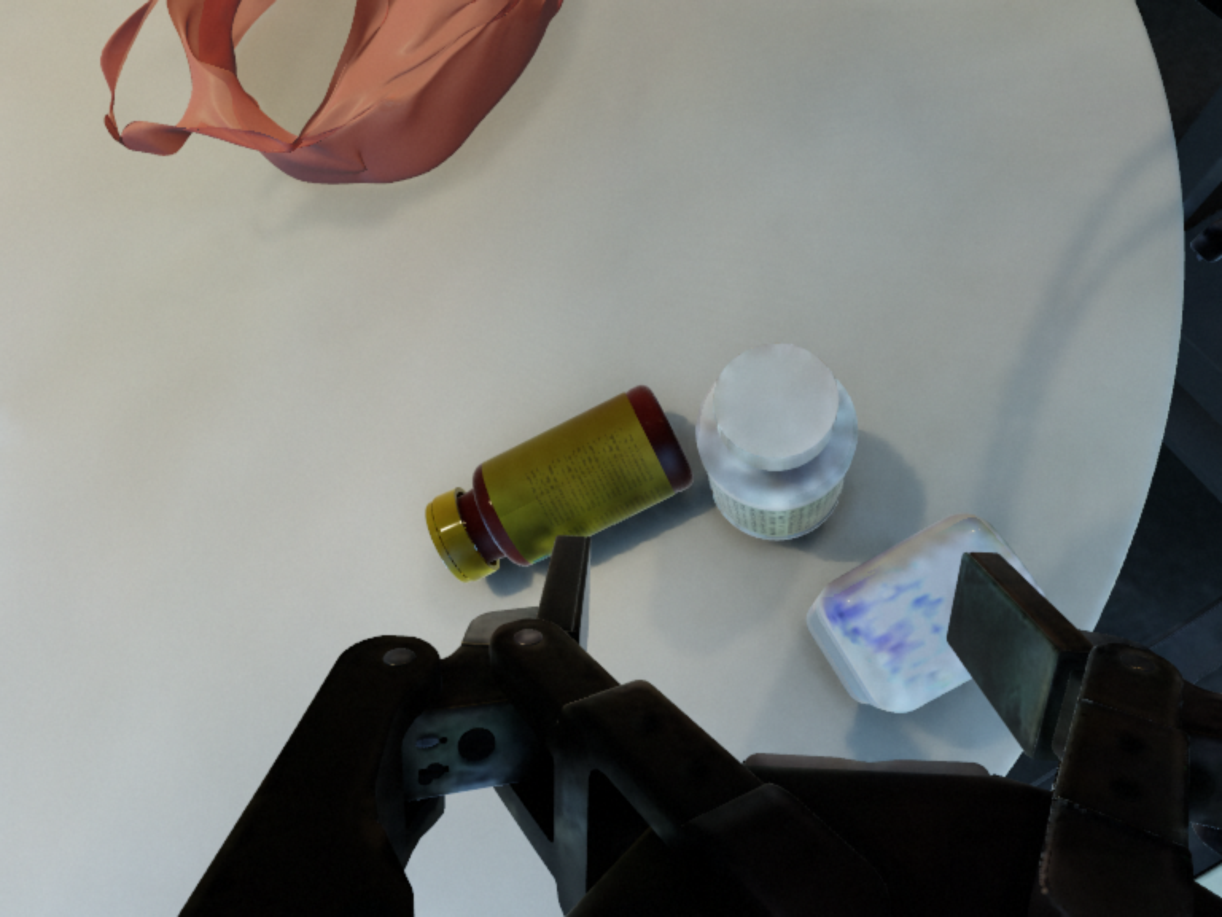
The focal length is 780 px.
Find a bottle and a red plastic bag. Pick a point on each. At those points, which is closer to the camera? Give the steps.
Bottle: at (535, 486), depth ≈ 31.1 cm
Red plastic bag: at (417, 109), depth ≈ 37.9 cm
Depths: 31.1 < 37.9
Answer: bottle
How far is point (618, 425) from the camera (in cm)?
31.1
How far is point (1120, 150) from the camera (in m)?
0.353
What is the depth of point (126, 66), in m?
0.500
